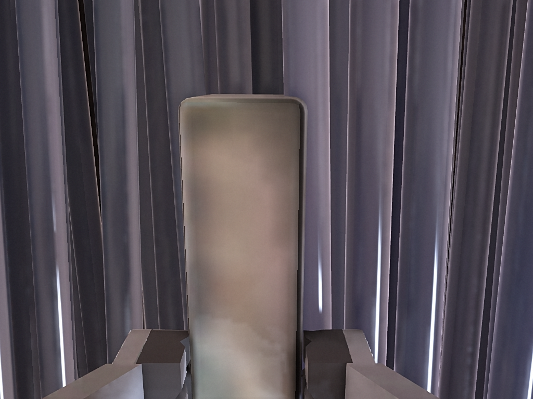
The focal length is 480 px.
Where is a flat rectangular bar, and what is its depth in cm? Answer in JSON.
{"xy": [259, 149], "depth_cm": 9.9}
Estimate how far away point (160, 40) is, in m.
0.139
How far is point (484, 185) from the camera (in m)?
0.131
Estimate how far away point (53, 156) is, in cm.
12.8
